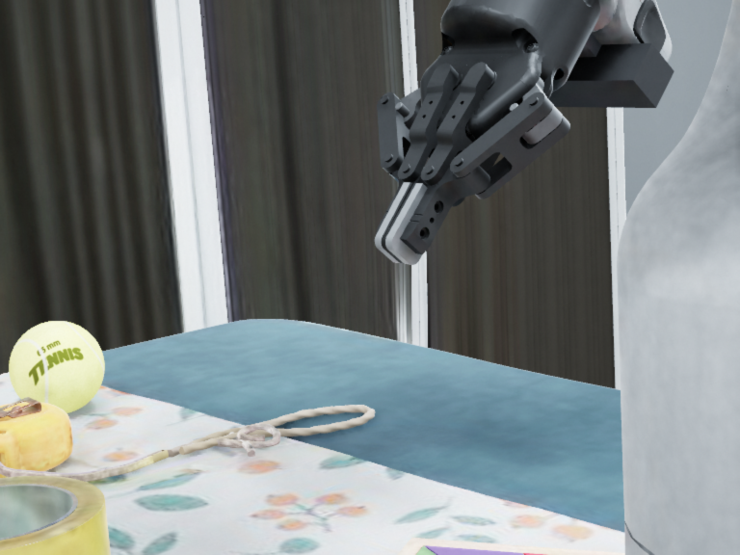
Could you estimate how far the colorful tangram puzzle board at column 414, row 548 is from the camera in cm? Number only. 71
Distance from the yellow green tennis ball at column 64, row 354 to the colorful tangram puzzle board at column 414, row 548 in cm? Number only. 37
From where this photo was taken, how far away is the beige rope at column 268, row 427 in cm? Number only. 92
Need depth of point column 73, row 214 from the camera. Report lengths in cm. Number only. 144
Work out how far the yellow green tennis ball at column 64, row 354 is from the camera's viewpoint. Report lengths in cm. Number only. 98
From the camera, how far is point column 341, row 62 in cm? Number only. 174
